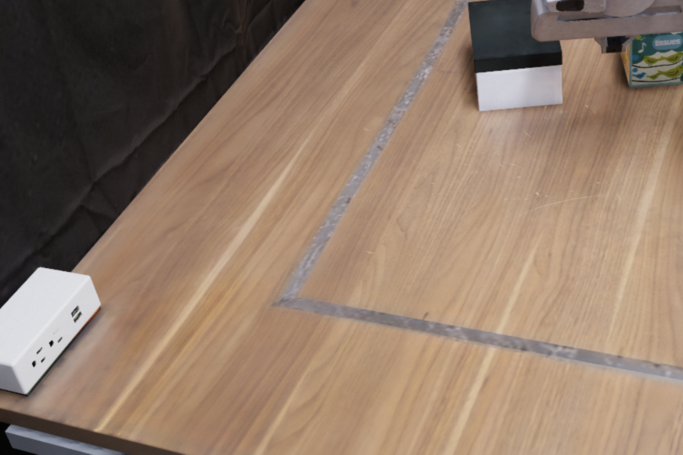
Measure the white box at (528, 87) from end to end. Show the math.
Physical size: about 11.0 cm
Endpoints: (477, 92), (561, 84)
Size in the image = sqrt((561 - 477)^2 + (92 - 84)^2) = 84 px
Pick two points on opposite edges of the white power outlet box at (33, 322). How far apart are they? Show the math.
Physical size: about 8.4 cm
Endpoints: (7, 301), (66, 350)
Size in the image = sqrt((66 - 7)^2 + (350 - 301)^2) = 77 px
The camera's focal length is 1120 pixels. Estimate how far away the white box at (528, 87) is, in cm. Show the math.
Depth = focal length * physical size / size in the image = 1120 * 11.0 / 84 = 146.7 cm
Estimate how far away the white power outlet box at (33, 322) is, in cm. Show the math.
Depth = focal length * physical size / size in the image = 1120 * 8.4 / 77 = 122.2 cm
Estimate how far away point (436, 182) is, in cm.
137.4
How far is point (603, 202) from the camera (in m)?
1.305
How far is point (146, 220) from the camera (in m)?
1.381
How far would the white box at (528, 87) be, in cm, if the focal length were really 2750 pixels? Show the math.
Depth = focal length * physical size / size in the image = 2750 * 11.0 / 84 = 360.1 cm
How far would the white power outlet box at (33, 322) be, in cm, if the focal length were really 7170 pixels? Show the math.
Depth = focal length * physical size / size in the image = 7170 * 8.4 / 77 = 782.2 cm
